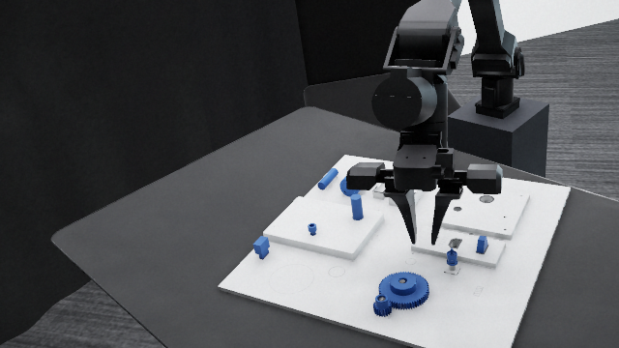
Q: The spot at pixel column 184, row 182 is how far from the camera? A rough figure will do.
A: 113 centimetres
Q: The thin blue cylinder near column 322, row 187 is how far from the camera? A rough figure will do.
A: 103 centimetres
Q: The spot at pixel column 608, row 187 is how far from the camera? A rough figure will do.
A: 222 centimetres
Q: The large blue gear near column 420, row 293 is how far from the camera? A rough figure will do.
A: 77 centimetres
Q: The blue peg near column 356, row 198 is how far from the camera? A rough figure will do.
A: 90 centimetres
